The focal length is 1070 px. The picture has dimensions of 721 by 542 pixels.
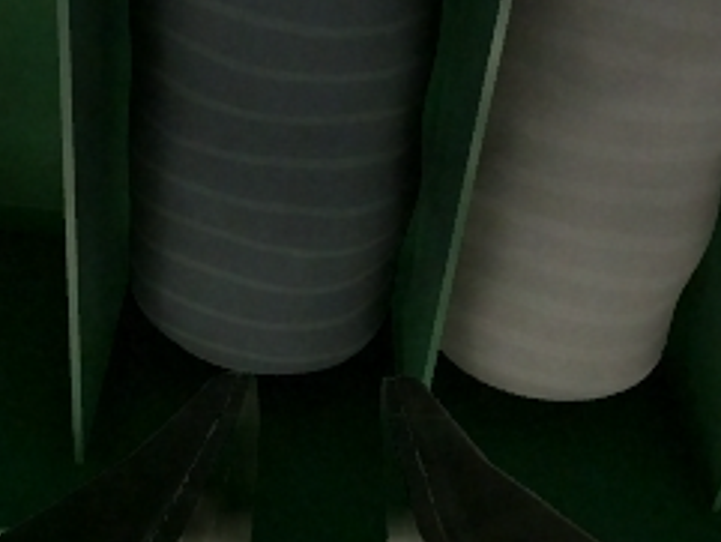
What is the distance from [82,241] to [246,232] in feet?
0.090

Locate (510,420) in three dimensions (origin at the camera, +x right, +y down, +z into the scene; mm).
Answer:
(30, 30, 218)

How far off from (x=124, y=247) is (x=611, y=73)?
0.108m

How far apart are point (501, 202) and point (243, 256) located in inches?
1.79

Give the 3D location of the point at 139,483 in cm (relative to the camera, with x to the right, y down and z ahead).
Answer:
(-2.1, 2.0, 10.2)

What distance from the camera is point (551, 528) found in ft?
0.303

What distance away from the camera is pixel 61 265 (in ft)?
0.776

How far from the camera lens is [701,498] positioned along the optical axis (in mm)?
208

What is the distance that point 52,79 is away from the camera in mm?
227

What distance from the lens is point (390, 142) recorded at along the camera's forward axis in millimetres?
183

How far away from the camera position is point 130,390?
0.211 meters

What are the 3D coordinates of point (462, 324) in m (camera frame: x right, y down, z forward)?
(0.019, 0.010, 0.202)

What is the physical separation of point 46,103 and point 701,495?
15.7 cm

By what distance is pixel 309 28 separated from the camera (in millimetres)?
163

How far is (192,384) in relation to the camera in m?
0.214

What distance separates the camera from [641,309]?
0.196m
